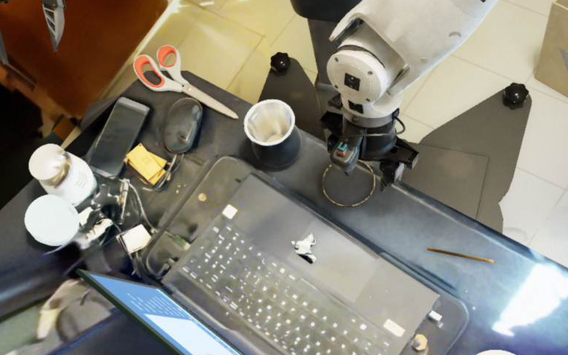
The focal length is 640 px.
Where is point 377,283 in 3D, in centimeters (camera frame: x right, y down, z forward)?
(14.1, 16.0, 96.6)

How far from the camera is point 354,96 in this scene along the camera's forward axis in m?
0.78

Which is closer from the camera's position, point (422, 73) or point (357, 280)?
point (422, 73)

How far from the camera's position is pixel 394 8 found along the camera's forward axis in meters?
0.67

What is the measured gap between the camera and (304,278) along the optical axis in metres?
0.99

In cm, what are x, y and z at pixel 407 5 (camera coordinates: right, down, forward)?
(12.5, -17.3, 65.8)

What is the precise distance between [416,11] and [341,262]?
447mm

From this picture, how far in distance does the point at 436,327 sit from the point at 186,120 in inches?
21.48

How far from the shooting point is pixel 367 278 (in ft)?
3.19

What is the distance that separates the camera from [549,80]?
6.223ft

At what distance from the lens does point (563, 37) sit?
170.4 centimetres

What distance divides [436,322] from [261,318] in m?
0.26

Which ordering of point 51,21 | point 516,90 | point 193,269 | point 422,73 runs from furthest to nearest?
point 516,90 > point 193,269 > point 51,21 > point 422,73

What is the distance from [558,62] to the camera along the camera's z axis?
5.922 ft

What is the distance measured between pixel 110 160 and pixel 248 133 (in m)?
0.29

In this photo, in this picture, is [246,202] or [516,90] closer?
[246,202]

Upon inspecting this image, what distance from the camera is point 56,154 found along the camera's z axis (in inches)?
41.80
